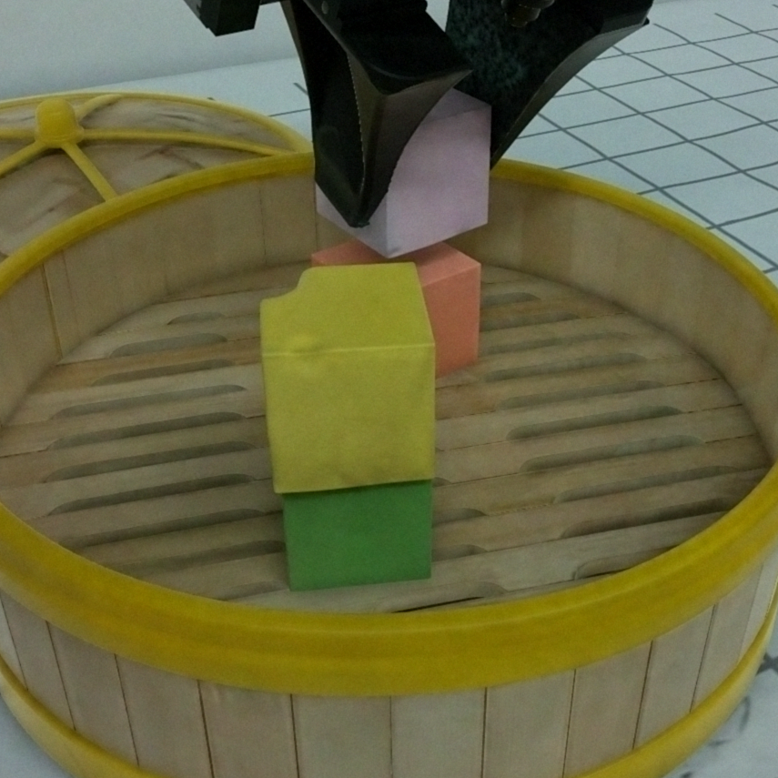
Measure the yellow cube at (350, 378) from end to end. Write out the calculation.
Actual size ≈ 4.8 cm
Opposite edges: (341, 265), (359, 485)
Size in pixels = √((359 − 341)² + (485 − 265)²) = 221 px
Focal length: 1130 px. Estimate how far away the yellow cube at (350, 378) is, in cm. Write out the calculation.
Depth = focal length × actual size ÷ size in pixels = 1130 × 4.8 ÷ 221 = 24.5 cm
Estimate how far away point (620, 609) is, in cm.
21.2
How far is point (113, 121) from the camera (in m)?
0.485
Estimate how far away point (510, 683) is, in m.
0.214
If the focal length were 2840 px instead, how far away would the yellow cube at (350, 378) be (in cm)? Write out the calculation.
Depth = focal length × actual size ÷ size in pixels = 2840 × 4.8 ÷ 221 = 61.7 cm
